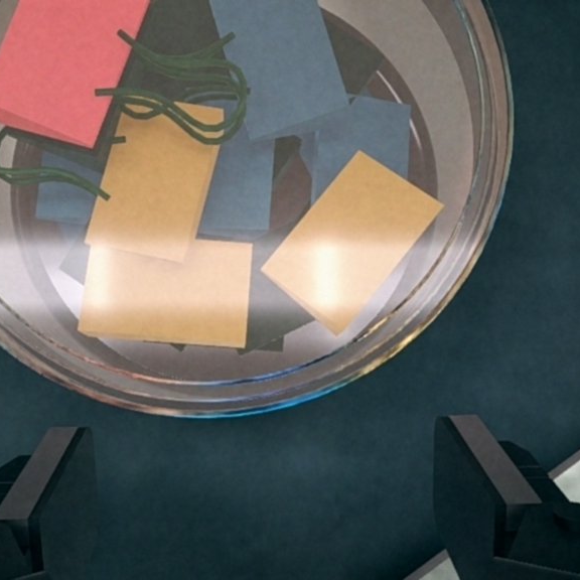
Centering the tool tip on the spot at (x=417, y=466) calls for a sideways translation of 3.5 cm right.
Seen from the wrist camera, the spot at (x=139, y=459) is offset from the fingertips by 2.7 cm left.
Looking down the gripper's axis, the fingertips are behind the spot at (x=417, y=466) by 3.3 cm.
